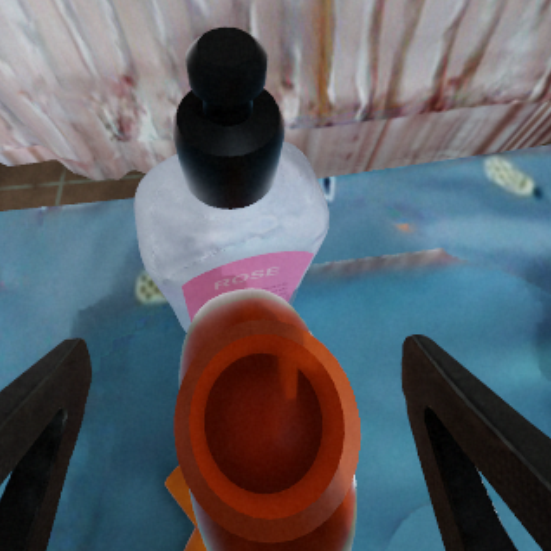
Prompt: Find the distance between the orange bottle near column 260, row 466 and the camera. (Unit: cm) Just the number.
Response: 7.1

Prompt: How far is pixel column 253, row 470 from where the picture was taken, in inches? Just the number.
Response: 2.8

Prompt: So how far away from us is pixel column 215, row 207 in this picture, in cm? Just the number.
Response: 12.0

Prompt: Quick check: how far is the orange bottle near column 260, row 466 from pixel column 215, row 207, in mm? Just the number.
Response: 74

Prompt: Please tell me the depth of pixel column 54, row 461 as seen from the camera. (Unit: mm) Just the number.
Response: 90

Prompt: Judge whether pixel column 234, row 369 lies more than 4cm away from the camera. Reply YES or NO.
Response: YES

